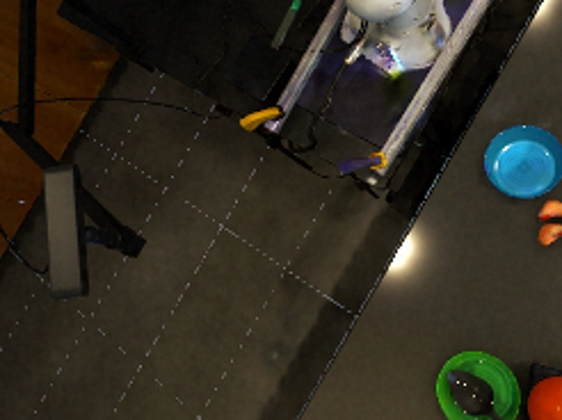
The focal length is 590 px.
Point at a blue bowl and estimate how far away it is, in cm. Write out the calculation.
Location: (542, 170)
Edges: (524, 125), (524, 198)
Apparent size = 198 − 125 = 73 px
Actual size ≈ 11.9 cm
Depth = focal length × actual size ÷ apparent size = 590 × 11.9 ÷ 73 = 96.2 cm
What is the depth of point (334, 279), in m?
1.990
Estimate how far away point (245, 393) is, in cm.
201.7
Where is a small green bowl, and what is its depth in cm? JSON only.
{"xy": [510, 402], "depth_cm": 90.2}
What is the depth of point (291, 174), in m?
2.137
